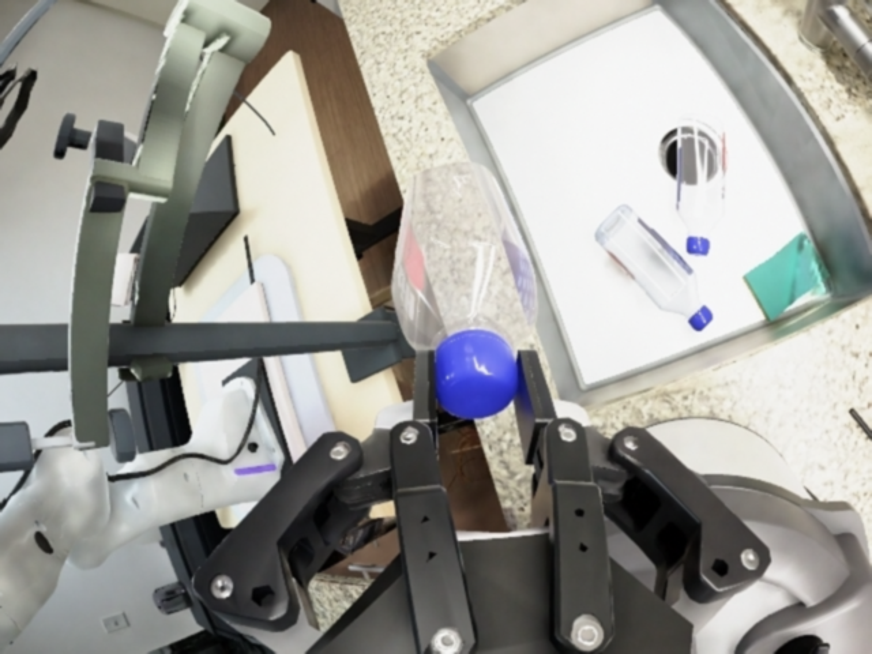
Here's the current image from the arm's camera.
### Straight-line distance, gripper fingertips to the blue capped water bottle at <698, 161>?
~43.3 cm

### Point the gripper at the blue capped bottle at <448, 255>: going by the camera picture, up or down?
Up

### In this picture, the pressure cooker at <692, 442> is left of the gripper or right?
Right

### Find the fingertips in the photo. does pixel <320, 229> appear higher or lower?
Higher

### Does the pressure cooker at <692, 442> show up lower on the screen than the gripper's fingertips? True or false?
True

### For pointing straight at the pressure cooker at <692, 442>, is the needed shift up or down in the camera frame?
Down

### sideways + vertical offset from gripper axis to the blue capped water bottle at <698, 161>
29.8 cm to the right and 6.4 cm up

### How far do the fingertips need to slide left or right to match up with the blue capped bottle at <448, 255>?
0.9 cm to the left

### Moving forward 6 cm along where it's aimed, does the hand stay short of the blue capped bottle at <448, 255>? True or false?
False

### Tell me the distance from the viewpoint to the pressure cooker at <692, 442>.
~23.0 cm

